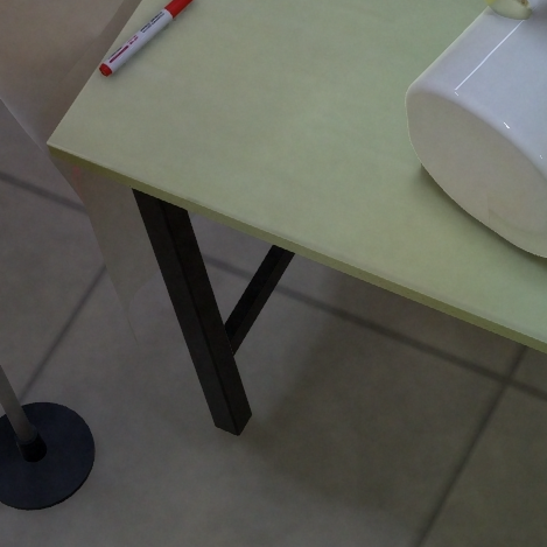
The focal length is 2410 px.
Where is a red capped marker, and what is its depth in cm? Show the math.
Pixel: (160, 18)
Edge pixels: (102, 73), (169, 12)
Span in the image = sqrt((169 - 102)^2 + (73 - 12)^2) = 91 px
True span ≈ 10.4 cm
Depth = focal length * true span / span in the image = 2410 * 10.4 / 91 = 275.4 cm
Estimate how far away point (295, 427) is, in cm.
328.1
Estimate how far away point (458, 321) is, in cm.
334.6
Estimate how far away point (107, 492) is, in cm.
325.3
